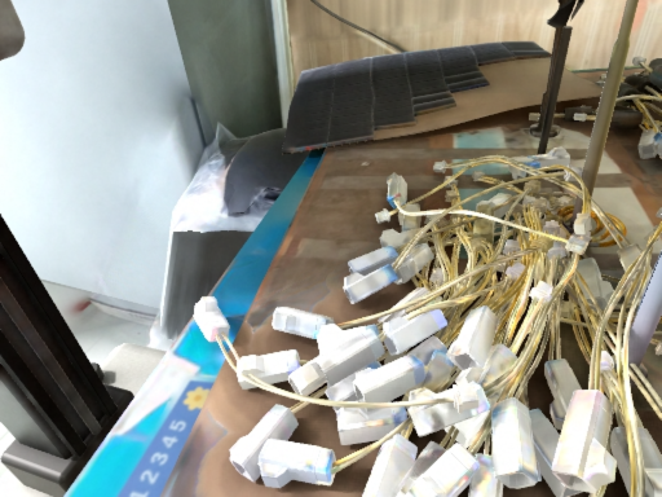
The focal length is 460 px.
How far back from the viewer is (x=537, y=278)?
8.36 inches

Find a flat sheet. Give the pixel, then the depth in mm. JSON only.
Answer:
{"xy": [330, 106], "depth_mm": 445}

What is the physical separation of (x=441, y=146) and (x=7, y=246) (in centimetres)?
48.7

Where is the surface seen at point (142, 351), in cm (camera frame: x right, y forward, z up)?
(-38.6, 93.5, -21.1)

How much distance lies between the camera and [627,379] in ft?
0.495

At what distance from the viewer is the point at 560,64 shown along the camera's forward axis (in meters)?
0.275

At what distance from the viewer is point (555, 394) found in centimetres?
16.9

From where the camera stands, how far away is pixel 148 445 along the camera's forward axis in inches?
7.26

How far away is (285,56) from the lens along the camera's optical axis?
1.069m

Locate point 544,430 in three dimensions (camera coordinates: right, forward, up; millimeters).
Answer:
(72, 153, -61)

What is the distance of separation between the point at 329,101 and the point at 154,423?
352 millimetres

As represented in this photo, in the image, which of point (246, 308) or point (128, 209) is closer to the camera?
point (246, 308)

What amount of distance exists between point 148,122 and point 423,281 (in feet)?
2.753

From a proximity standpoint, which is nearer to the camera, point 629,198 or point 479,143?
point 629,198

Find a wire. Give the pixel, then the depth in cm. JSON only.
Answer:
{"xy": [625, 253], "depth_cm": 20.2}

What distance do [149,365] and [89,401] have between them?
0.706 feet

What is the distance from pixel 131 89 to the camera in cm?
87.3

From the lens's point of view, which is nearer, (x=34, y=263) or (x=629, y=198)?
(x=629, y=198)

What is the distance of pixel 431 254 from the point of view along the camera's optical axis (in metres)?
0.242
